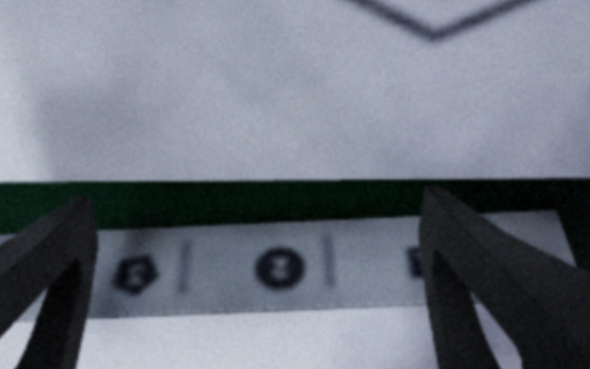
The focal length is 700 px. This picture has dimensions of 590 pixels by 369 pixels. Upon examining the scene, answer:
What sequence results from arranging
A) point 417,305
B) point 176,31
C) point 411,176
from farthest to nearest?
point 417,305 > point 411,176 > point 176,31

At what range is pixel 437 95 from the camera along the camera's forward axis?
0.405 feet

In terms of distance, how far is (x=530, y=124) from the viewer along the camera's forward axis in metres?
0.13

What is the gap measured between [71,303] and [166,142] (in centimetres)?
4.2

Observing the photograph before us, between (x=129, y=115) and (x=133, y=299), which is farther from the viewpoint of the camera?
(x=133, y=299)

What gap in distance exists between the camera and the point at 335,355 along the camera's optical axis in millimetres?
192

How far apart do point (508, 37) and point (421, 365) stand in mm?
112

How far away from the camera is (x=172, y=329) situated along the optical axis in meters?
0.18

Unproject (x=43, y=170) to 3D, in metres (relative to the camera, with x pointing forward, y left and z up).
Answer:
(0.135, 0.049, 0.003)

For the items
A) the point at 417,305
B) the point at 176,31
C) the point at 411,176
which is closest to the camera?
the point at 176,31

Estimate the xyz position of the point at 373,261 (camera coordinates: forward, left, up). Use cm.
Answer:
(18.4, -2.1, -2.0)

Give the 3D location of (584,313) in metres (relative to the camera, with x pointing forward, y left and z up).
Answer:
(0.092, -0.038, -0.017)

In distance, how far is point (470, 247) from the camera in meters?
0.12

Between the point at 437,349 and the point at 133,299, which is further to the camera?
the point at 133,299

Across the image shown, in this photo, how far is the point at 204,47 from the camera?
114 mm

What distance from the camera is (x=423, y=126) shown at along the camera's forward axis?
0.13 meters

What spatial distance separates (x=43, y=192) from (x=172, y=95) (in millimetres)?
78

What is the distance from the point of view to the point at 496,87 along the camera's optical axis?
0.12 m

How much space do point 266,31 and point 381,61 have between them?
0.02m

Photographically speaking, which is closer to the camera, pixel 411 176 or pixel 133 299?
pixel 411 176

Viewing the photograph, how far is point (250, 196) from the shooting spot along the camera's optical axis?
0.613 feet

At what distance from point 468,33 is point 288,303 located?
0.09 meters

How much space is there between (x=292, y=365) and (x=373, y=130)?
0.301 feet
